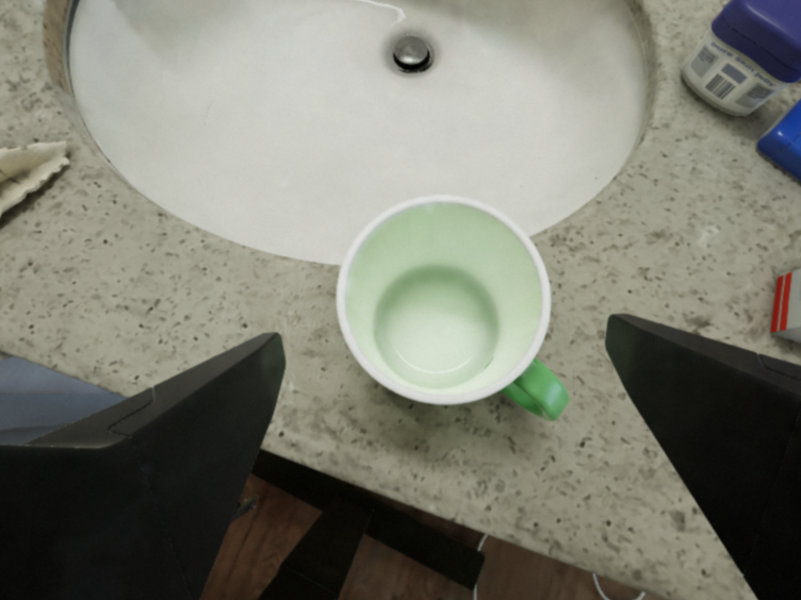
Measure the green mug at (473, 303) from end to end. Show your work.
True span ≈ 7.5 cm
Opposite edges: (337, 284), (549, 315)
Span in the image = √((549 − 337)² + (315 − 284)²) = 214 px
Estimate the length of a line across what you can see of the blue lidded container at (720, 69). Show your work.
True span ≈ 5.5 cm
Opposite edges: (721, 10), (793, 82)
Span in the image = √((793 − 721)² + (82 − 10)²) = 102 px
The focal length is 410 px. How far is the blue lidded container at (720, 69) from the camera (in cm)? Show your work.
Distance from the camera = focal length × true span ÷ span in the image = 410 × 5.5 ÷ 102 = 22.1 cm
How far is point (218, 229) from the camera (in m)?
0.32
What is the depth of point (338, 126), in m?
0.41
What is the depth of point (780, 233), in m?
0.24
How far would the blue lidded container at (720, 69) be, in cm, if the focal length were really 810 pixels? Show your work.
Distance from the camera = focal length × true span ÷ span in the image = 810 × 5.5 ÷ 102 = 43.7 cm
